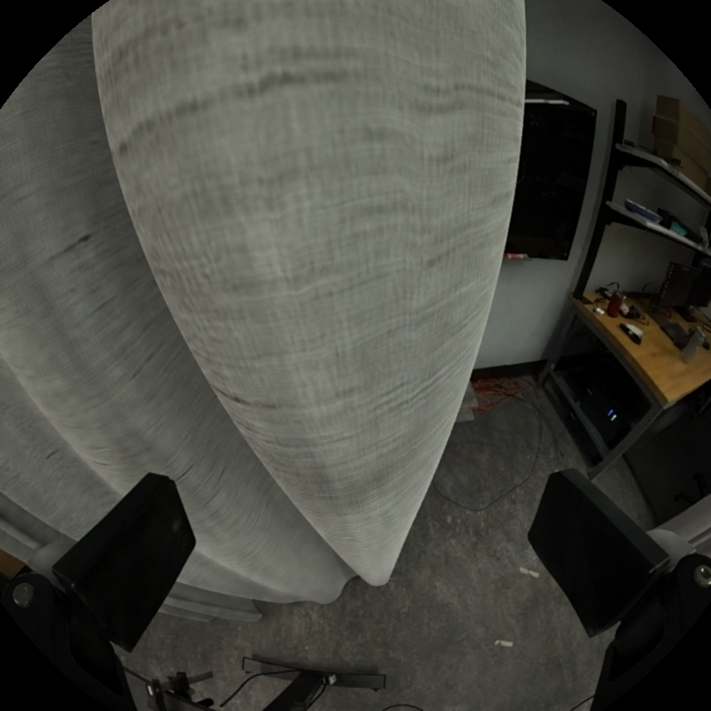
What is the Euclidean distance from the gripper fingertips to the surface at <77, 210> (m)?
0.147 m away.
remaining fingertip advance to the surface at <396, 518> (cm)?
7.0 cm or so.
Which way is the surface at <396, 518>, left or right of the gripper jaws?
Right!
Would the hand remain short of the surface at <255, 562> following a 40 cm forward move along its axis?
no
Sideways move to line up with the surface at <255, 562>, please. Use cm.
13.7 cm left, more or less.
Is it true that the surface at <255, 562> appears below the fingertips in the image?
Yes.
